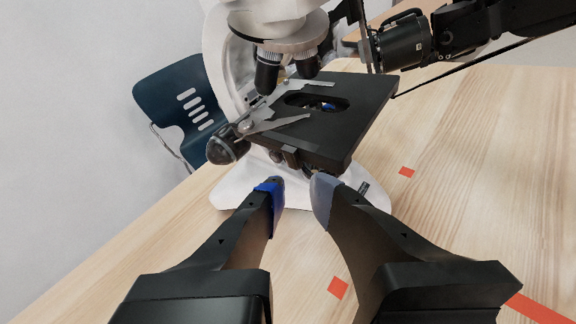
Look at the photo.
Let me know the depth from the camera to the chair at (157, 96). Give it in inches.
37.9
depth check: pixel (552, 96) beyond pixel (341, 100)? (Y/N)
Y
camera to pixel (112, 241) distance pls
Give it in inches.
15.2
